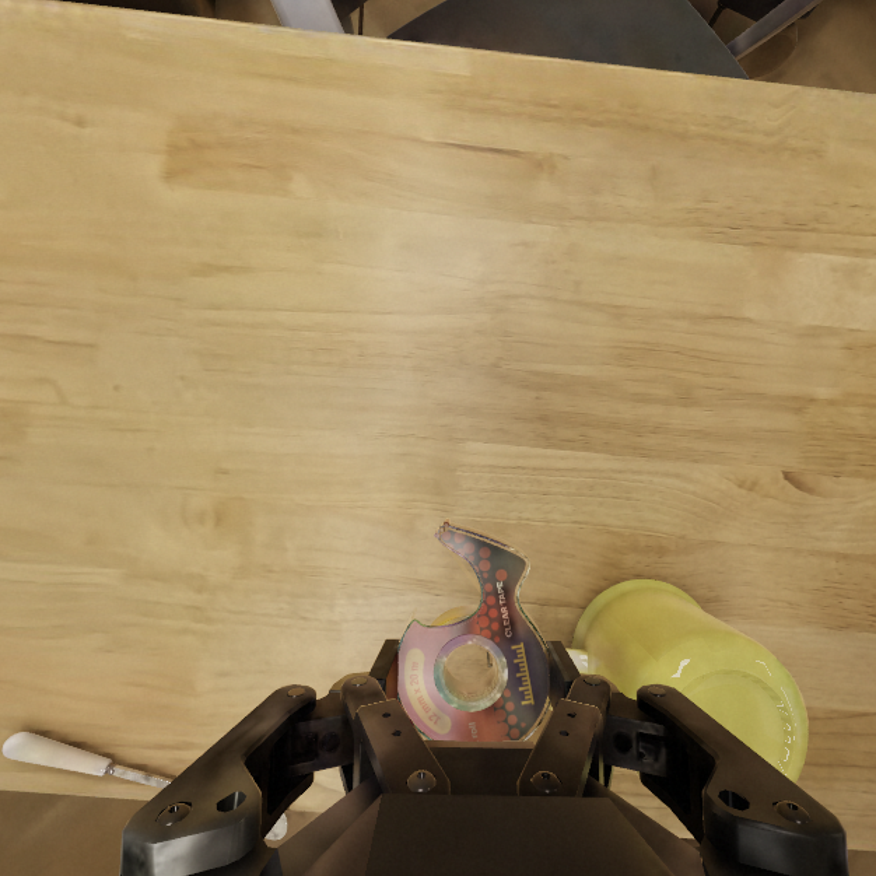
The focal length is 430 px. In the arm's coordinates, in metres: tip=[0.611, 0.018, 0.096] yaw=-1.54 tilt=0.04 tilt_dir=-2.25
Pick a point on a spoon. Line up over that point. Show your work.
Spoon: pixel (23, 749)
Where the gripper would land: (465, 593)
Offset right in the picture ≈ -0.262 m
Offset up in the picture ≈ -0.084 m
Picture right, in the arm's axes = (cos(yaw), sin(yaw)) = (cos(-1.54), sin(-1.54)) = (0.031, -1.000)
Picture up, in the arm's axes = (-sin(yaw), cos(yaw)) = (1.000, 0.031)
Move = offset right · picture right + offset up · picture up = -0.262 · (0.031, -1.000) + (-0.084) · (1.000, 0.031) = (-0.092, 0.259) m
Target = tip + move = (0.611, 0.018) + (-0.092, 0.259) = (0.519, 0.277) m
Length of the move = √((-0.092)² + 0.259²) = 0.275 m
Lined up before the move (within 0.02 m)? 0.275 ≥ 0.02, so no
